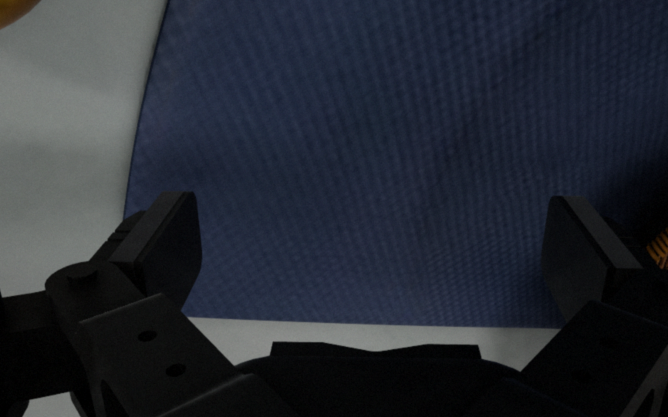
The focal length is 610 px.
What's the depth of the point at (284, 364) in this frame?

8.6 cm

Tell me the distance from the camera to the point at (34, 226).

24.2 cm

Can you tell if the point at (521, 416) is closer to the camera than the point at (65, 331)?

Yep

